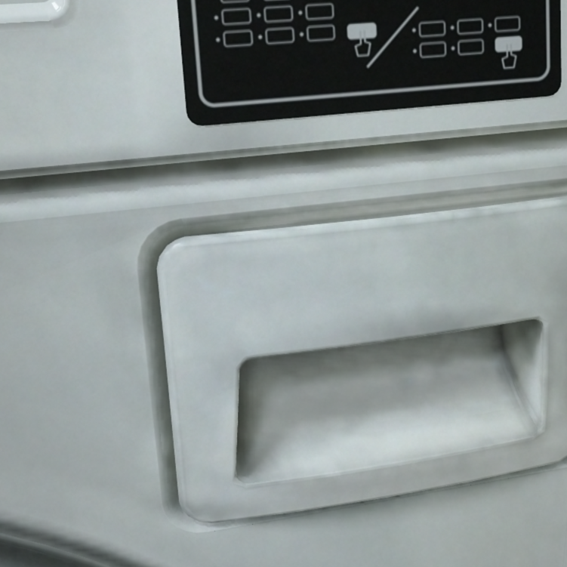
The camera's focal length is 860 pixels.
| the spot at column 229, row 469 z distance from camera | 26.4 cm |
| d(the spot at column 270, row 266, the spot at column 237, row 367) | 3.2 cm |
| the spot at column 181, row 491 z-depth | 26.6 cm |
